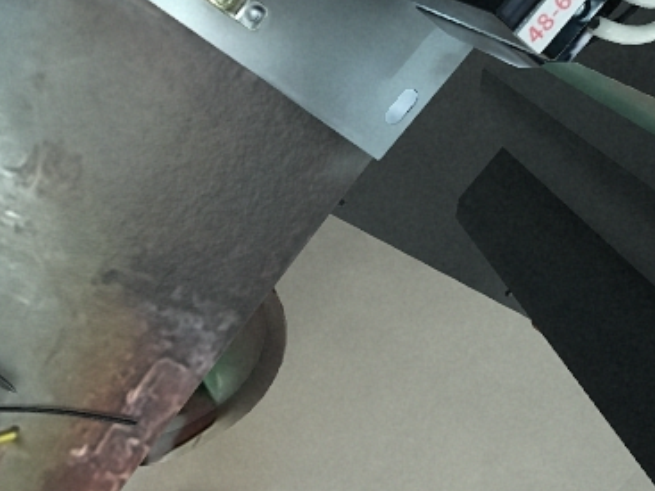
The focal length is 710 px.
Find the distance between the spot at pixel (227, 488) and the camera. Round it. 134 cm
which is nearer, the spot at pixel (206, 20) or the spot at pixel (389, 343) the spot at pixel (206, 20)
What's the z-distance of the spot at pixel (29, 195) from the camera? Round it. 29 cm
